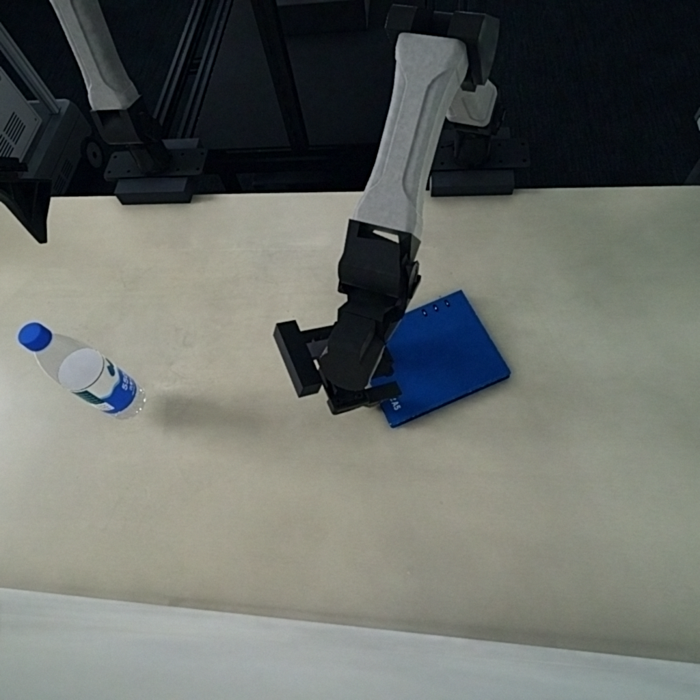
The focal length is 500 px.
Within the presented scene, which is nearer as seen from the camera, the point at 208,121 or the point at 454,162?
the point at 454,162

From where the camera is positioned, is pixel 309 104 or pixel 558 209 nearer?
pixel 558 209

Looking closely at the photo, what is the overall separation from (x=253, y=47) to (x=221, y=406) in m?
0.893

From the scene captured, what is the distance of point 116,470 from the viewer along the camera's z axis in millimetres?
734

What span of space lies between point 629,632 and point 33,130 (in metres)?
2.274

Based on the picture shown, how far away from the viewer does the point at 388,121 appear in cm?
48.8

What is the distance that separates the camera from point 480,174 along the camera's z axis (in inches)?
34.43

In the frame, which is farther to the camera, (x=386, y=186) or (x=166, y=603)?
(x=166, y=603)

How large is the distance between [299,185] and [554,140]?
1.184 meters

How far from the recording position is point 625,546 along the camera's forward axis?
0.613 metres

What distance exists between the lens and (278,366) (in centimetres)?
78.0

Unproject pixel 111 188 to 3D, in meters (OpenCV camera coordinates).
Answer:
(-0.991, -0.672, 2.093)

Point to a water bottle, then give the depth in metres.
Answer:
(81, 357), 0.629 metres

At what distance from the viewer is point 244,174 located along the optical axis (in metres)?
2.038

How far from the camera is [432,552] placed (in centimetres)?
63.6

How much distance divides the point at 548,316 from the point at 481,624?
0.437m

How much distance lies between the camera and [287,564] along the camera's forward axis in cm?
64.9

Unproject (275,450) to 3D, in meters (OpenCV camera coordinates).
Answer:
(-0.107, 0.144, 0.720)
